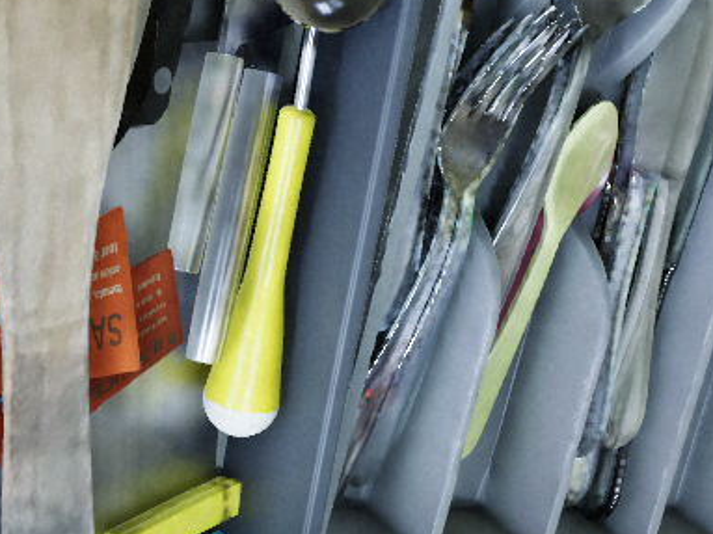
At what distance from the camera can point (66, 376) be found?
1.311 ft

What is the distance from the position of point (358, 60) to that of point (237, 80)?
48 mm

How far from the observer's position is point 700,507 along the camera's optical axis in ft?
2.16

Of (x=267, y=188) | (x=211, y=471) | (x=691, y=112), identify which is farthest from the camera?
(x=691, y=112)

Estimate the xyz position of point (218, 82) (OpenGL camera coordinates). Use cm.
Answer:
(-4.3, 5.7, -43.0)

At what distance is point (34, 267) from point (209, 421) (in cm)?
12.6

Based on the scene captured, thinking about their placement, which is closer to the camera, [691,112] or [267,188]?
[267,188]

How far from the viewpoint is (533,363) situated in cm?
57.3

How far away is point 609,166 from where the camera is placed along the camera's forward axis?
0.57 meters

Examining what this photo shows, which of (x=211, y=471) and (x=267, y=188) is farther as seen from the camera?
(x=211, y=471)

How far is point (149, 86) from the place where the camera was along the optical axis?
0.41m

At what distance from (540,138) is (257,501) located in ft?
0.57

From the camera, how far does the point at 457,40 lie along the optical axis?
19.26 inches

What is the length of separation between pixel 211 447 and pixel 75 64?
0.576 ft

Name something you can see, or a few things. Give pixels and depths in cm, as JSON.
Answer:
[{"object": "fork", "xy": [460, 168], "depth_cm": 50.6}, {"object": "wooden spatula", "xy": [53, 123], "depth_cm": 37.1}]

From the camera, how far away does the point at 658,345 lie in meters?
0.60

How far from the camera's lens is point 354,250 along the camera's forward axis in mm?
461

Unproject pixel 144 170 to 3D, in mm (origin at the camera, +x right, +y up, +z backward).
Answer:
(-66, 30, -432)
